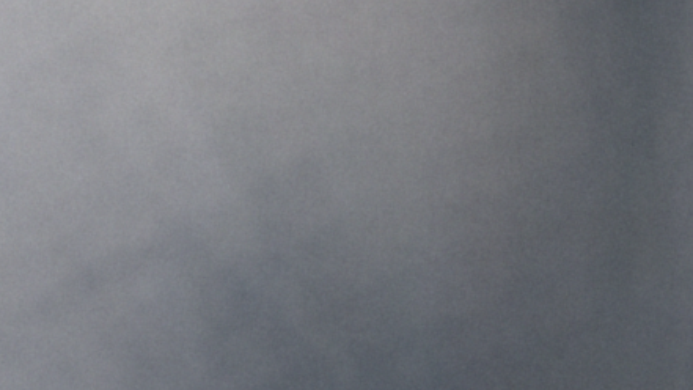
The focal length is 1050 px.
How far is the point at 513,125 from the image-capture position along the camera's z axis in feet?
0.279

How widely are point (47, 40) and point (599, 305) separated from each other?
0.051 metres

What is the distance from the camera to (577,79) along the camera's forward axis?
0.083 meters

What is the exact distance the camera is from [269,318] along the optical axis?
0.306 ft

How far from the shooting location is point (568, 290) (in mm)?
89

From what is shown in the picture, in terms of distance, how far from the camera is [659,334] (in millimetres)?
89

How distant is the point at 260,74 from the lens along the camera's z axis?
0.087 metres

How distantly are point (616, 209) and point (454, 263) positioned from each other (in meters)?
0.014

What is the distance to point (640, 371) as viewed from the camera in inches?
3.54

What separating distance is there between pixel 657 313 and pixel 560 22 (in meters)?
0.026

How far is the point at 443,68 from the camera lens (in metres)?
0.085

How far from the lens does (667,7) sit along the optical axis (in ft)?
0.265

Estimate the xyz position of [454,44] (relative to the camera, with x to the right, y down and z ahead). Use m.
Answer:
(0.009, -0.012, 0.084)

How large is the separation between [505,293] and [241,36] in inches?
1.21

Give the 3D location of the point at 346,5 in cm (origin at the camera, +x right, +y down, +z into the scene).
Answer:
(0.0, -1.5, 8.4)

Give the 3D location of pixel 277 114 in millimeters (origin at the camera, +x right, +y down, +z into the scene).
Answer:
(-6, -7, 88)
